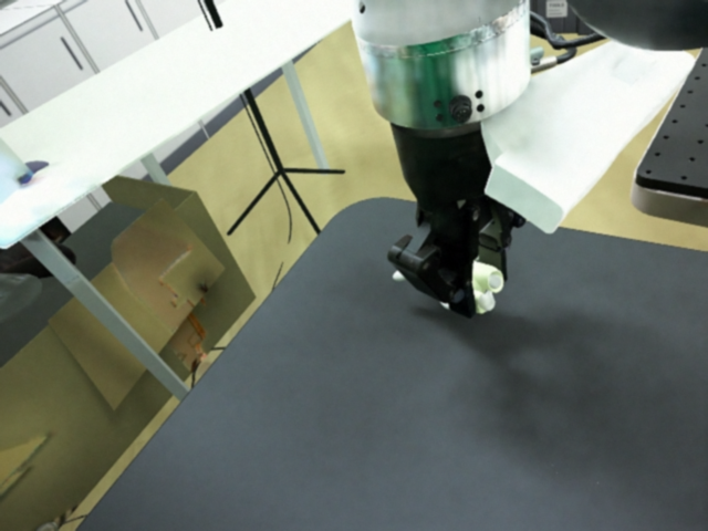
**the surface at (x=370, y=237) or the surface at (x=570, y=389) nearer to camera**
Of the surface at (x=570, y=389) and the surface at (x=370, y=237), the one nearer the lens is the surface at (x=570, y=389).

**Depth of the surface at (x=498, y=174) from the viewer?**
Measured from the camera, the surface at (x=498, y=174) is 23.0 cm away.

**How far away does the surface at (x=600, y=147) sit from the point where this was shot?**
The surface at (x=600, y=147) lies at roughly 23.3 cm from the camera.

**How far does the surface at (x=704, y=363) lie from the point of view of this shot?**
The surface at (x=704, y=363) lies at roughly 36.8 cm from the camera.

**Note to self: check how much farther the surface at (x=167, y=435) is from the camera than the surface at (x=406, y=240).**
In this image, the surface at (x=167, y=435) is behind the surface at (x=406, y=240) by roughly 10.7 cm.

